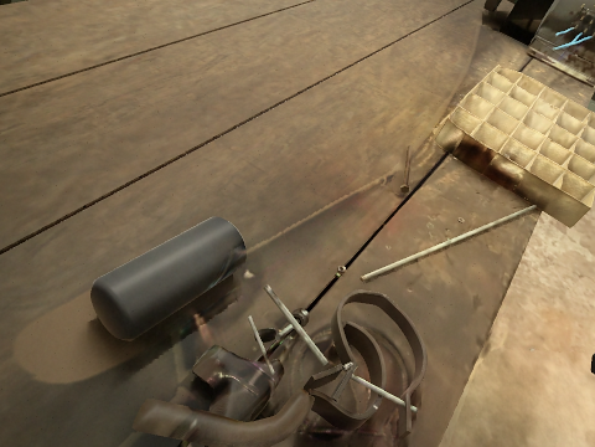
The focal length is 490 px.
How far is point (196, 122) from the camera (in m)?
0.58
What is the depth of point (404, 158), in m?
0.65
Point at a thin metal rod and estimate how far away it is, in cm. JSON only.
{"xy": [314, 350], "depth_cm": 35.2}
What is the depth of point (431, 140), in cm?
70.6
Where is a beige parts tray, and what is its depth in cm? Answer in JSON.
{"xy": [541, 174], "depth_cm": 69.8}
